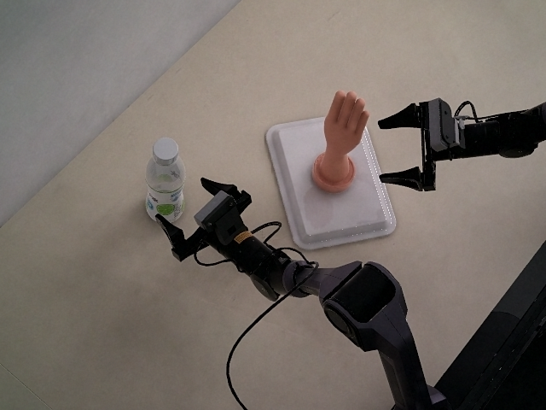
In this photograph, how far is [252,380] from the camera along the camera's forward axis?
174.0cm

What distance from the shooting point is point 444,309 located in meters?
1.83

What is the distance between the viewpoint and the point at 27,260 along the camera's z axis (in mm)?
1789

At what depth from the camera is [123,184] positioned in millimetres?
1868

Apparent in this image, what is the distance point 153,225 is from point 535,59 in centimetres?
83.5

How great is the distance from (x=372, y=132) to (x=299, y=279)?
505 mm

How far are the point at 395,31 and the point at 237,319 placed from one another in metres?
0.68

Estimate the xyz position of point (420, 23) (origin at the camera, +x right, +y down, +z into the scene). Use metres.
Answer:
(0.295, -0.363, 2.080)

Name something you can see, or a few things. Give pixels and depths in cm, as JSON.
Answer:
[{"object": "clear bottle", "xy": [169, 196], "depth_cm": 174.0}, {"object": "white bottle cap", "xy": [164, 149], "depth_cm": 165.0}, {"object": "salmon-pink hand sculpture", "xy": [350, 124], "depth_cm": 171.2}]

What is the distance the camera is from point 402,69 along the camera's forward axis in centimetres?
203.0

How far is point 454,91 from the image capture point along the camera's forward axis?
2.02 meters

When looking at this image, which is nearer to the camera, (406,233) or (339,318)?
(339,318)

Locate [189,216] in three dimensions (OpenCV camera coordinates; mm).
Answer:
(-148, 21, 1854)

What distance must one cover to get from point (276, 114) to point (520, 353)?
881 mm

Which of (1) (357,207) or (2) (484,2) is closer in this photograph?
(1) (357,207)

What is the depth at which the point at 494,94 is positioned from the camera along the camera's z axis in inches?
79.80

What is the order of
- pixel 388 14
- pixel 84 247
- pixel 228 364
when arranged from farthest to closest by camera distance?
pixel 388 14
pixel 84 247
pixel 228 364

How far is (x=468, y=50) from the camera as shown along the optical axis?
206.4 cm
